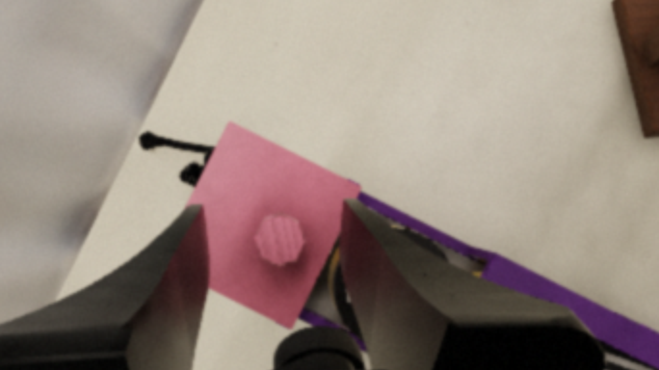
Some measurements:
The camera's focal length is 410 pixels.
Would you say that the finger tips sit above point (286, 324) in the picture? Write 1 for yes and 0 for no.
1

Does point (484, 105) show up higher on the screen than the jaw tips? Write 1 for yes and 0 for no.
1

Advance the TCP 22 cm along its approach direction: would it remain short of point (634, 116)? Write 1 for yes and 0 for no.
0

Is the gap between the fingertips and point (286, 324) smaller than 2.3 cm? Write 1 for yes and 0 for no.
0

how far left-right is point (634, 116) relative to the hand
21.4 cm right

